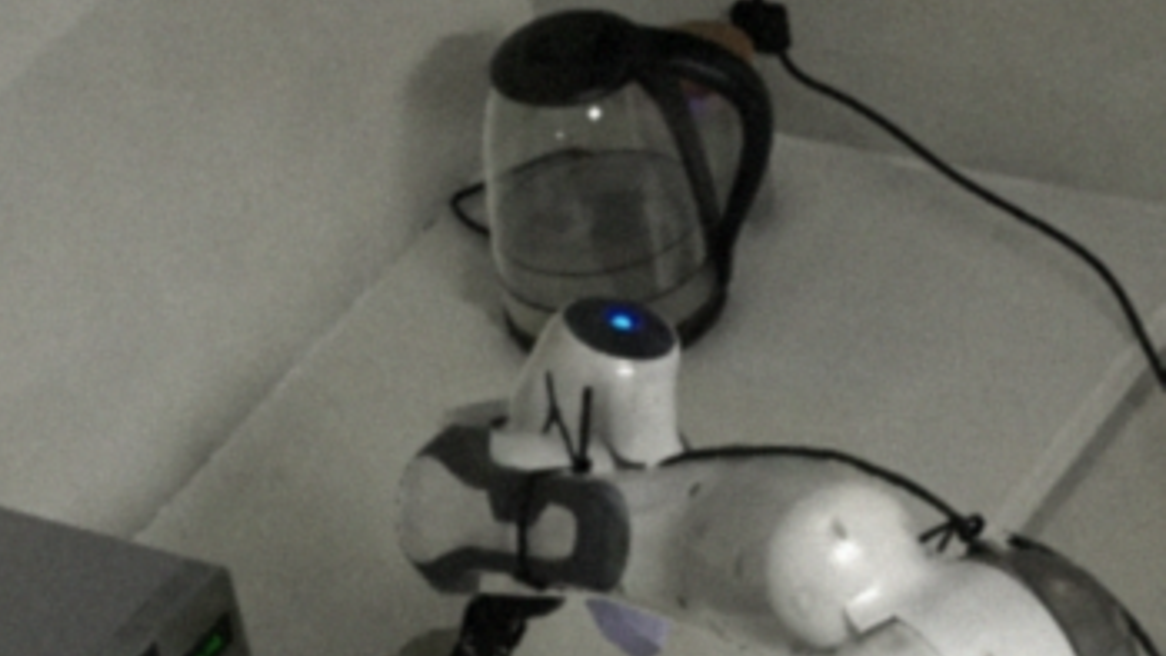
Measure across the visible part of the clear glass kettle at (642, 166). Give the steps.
Real size ≈ 20.1 cm
Endpoints: (486, 179), (768, 157)
Apparent size = √((768 − 486)² + (179 − 157)²) = 283 px
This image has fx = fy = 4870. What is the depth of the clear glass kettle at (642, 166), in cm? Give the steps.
Distance = focal length × real size ÷ apparent size = 4870 × 20.1 ÷ 283 = 345.9 cm
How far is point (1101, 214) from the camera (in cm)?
356.3
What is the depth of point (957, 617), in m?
2.515
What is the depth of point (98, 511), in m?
3.479
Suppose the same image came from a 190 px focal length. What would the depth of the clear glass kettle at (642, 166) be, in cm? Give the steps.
Distance = focal length × real size ÷ apparent size = 190 × 20.1 ÷ 283 = 13.5 cm
